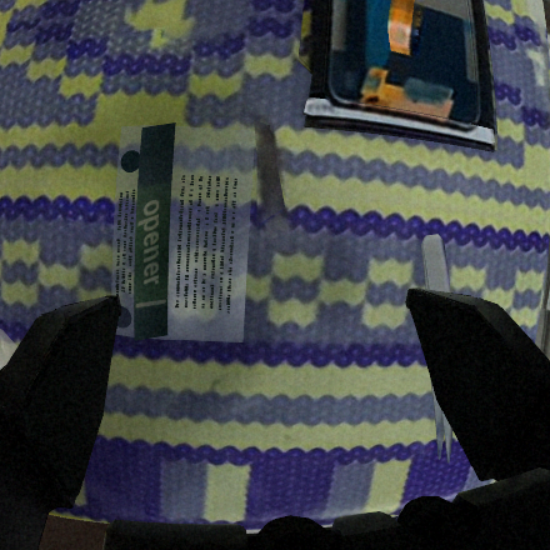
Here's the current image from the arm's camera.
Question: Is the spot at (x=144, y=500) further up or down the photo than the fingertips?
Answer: Down.

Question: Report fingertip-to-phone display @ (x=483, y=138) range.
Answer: 130 mm.

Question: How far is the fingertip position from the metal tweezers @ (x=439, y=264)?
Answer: 96 mm.

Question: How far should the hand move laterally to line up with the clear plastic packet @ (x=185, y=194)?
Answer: 27 mm to the left.

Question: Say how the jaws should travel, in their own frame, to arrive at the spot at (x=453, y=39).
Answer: 94 mm to the right, 82 mm up and 87 mm forward.

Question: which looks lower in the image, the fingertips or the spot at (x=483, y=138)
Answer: The fingertips.

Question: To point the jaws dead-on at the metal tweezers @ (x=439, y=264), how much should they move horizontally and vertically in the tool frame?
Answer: 80 mm to the right and 17 mm down.

